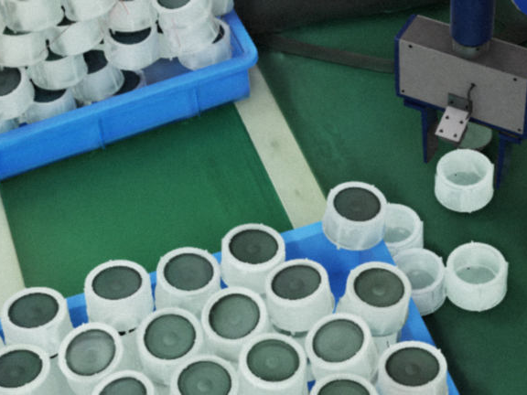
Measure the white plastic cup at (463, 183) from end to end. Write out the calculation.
Physical size: about 7.3 cm
Endpoints: (462, 212), (466, 149)
Size in pixels = sqrt((466 - 462)^2 + (212 - 149)^2) = 63 px
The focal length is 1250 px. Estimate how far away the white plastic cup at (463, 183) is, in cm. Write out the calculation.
Depth = focal length * physical size / size in pixels = 1250 * 7.3 / 63 = 144.8 cm
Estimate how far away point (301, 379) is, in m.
1.147
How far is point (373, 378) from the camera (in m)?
1.179
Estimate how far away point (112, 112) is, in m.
1.472
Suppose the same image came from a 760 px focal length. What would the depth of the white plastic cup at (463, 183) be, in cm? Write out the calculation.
Depth = focal length * physical size / size in pixels = 760 * 7.3 / 63 = 88.1 cm
